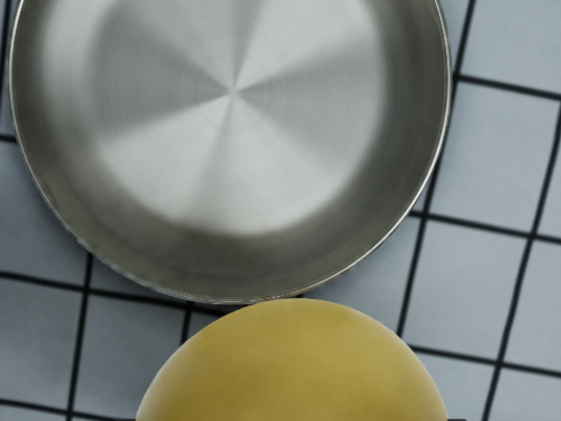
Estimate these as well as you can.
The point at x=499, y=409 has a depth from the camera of 21.1 centimeters.
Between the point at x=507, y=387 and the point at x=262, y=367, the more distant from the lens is the point at x=507, y=387.
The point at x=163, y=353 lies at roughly 21.1 centimeters from the camera.
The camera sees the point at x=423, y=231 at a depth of 20.5 centimeters.
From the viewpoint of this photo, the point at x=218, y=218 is 20.3 centimeters away.
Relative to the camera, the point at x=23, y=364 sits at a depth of 21.2 centimeters.
